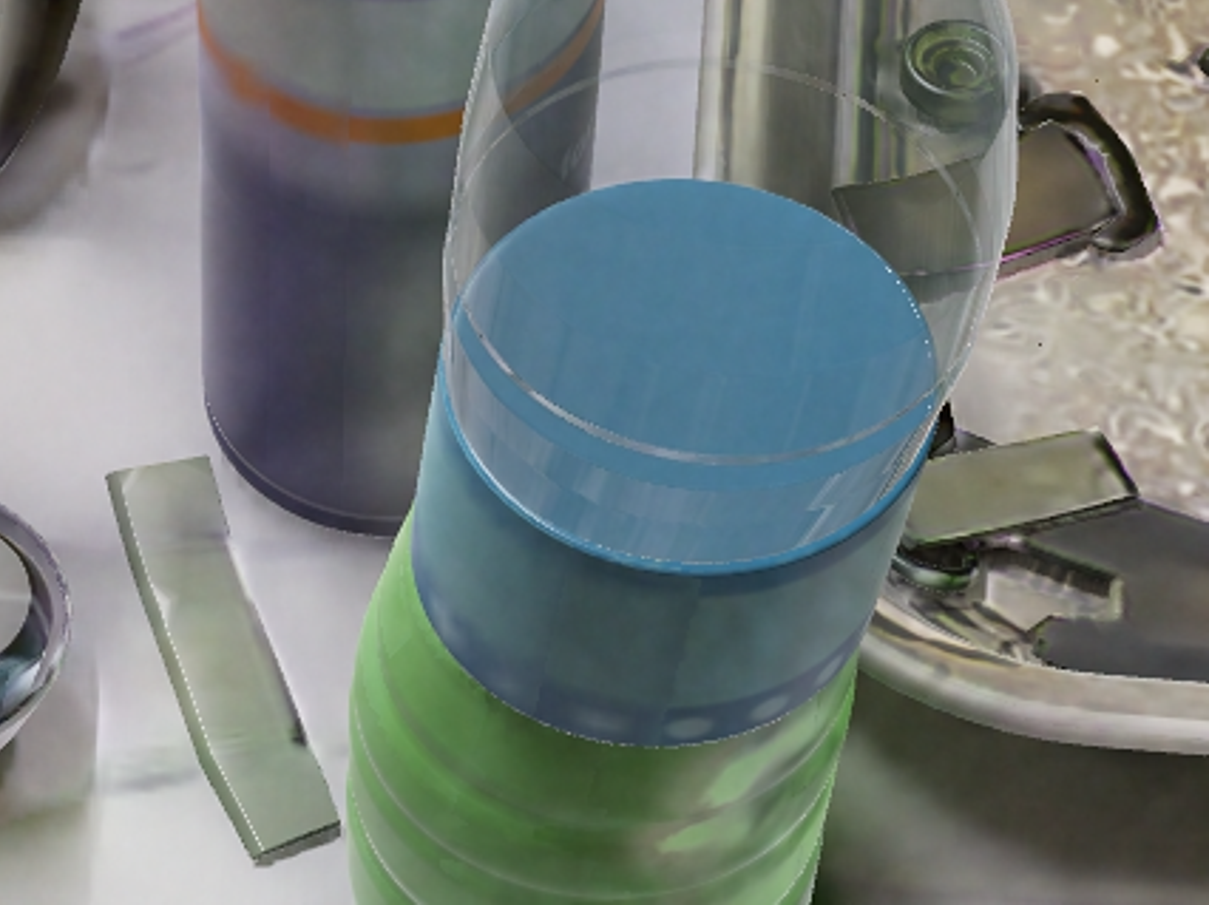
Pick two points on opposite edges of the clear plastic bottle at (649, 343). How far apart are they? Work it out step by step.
Actual size ≈ 5.6 cm
Edge pixels: (443, 302), (944, 403)
Size in pixels = √((944 - 443)² + (403 - 302)²) = 511 px
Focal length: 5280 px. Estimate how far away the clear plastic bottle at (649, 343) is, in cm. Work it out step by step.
Distance = focal length · actual size / size in pixels = 5280 · 5.6 / 511 = 57.9 cm
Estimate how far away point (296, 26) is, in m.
0.656
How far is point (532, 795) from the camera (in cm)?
62.6
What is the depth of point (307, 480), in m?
0.728
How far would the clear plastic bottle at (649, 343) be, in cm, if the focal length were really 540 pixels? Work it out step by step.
Distance = focal length · actual size / size in pixels = 540 · 5.6 / 511 = 5.9 cm
